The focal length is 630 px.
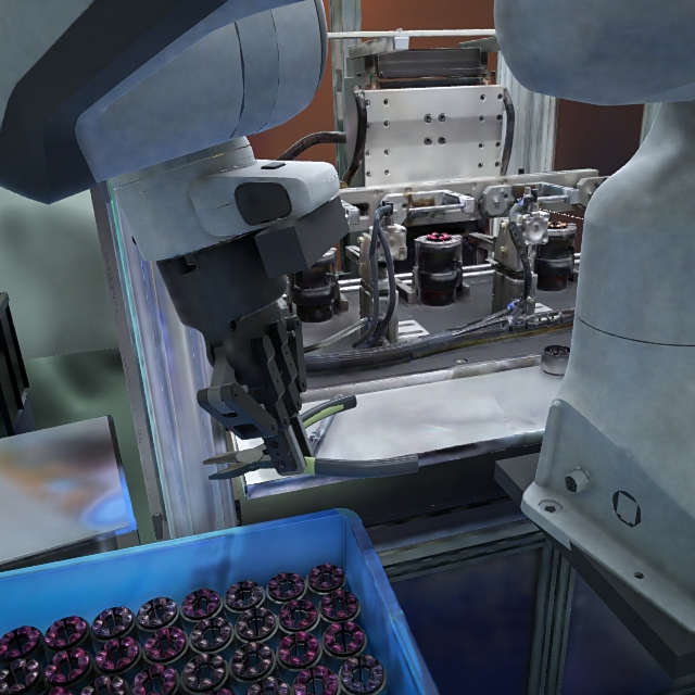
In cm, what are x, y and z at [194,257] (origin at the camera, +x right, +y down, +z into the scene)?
(-9.1, -5.3, 37.8)

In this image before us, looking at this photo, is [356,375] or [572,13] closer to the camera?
[572,13]

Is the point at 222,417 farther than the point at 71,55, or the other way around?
the point at 222,417

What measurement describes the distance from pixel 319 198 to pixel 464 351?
16.32 inches

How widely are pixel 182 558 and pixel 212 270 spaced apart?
0.294 meters

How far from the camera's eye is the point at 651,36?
0.984ft

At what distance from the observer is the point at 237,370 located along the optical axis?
0.401 meters

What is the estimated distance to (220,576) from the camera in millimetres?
564

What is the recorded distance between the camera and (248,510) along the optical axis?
2.274 feet

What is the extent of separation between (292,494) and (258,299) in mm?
364

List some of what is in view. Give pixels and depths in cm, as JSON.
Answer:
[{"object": "stator", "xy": [205, 664], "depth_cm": 48.0}, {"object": "green handled wire cutters", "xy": [356, 467], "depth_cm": 45.2}]

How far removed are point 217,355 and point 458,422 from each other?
0.959 ft

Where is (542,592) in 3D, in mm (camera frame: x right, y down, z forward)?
(269, 338, 874)

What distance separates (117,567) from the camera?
21.23 inches

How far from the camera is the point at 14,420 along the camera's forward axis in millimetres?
1324

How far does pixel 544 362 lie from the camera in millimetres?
703

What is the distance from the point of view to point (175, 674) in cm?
46.9

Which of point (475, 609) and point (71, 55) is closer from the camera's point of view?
point (71, 55)
